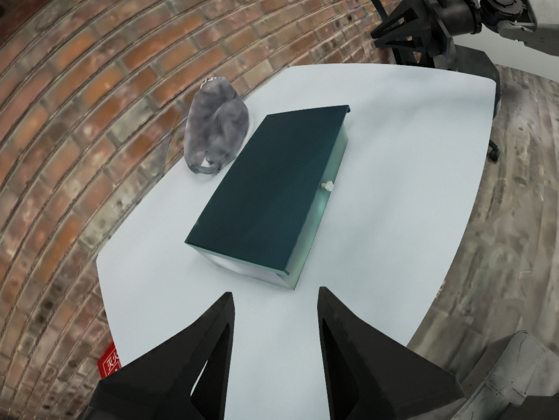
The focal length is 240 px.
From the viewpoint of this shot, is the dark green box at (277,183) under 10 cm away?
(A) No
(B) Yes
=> A
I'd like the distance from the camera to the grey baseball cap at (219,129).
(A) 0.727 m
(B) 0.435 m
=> B
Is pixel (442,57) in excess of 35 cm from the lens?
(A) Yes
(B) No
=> A
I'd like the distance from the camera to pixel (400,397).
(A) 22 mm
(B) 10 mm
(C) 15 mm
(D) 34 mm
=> D
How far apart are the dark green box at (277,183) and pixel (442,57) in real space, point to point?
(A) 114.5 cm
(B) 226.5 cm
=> A
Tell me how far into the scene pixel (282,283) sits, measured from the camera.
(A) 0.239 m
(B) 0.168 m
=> A
